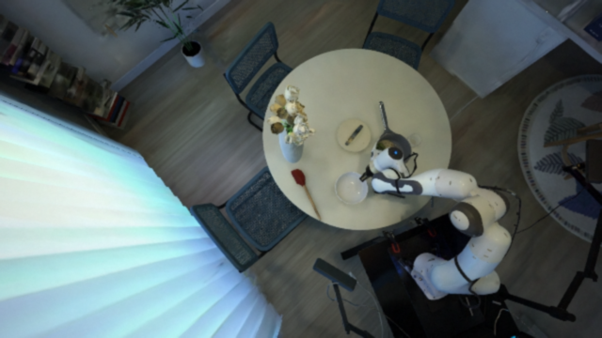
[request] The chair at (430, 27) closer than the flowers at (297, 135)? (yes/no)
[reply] no
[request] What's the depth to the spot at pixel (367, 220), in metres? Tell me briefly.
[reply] About 1.64 m.
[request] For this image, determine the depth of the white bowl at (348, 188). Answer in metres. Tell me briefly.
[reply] Close to 1.63 m.
